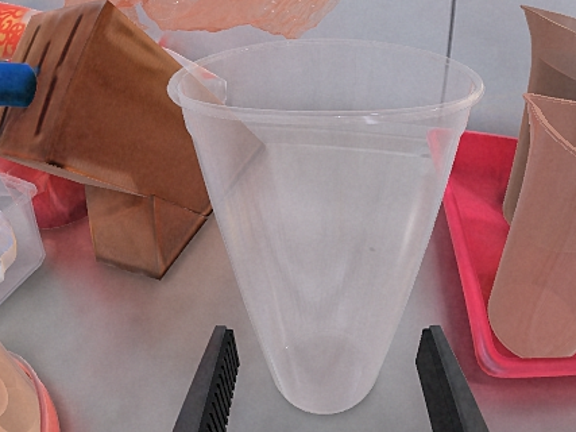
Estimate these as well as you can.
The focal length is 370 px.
Input: Exercise: find the lateral displacement from the fingertips to the blue handled knife near (6, 78).
Output: 15.5 cm left
Input: Up or down, and how much, to bring the fingers in line with the blue handled knife near (6, 78) in the wrist camera picture?
Output: 11.7 cm up
Input: my fingertips and the surface at (174, 296), less than 10 cm apart?
Output: no
Input: Left or right of the gripper: the surface at (158, 158)?
Output: left
